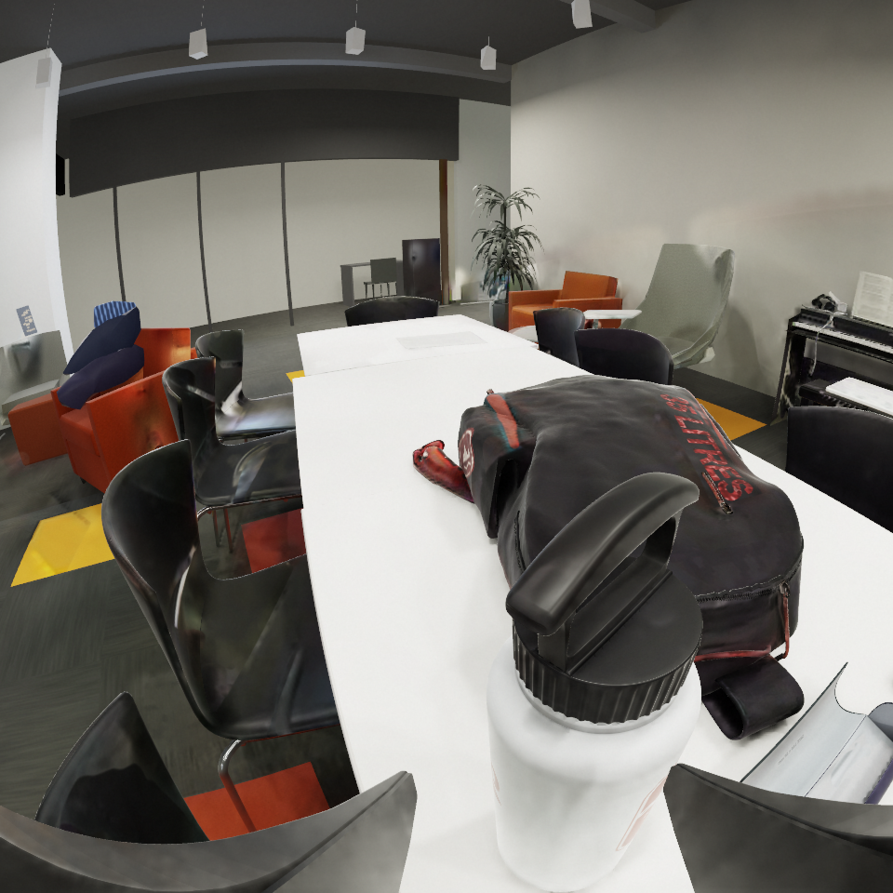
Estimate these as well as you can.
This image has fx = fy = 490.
The off-center distance of the white water bottle at (560,796) from the gripper centerline is 1.2 cm to the right.
I need to move sideways to line up with pixel (476,852), and the move is 3.0 cm to the left.
In the gripper's forward direction, the gap from the tips to the white water bottle at (560,796) measures 3.7 cm.
The gap from the gripper tips to pixel (433,670) is around 34.9 cm.
In the gripper's own frame, the white water bottle at (560,796)'s up/down displacement from the approach line is 6.7 cm down.
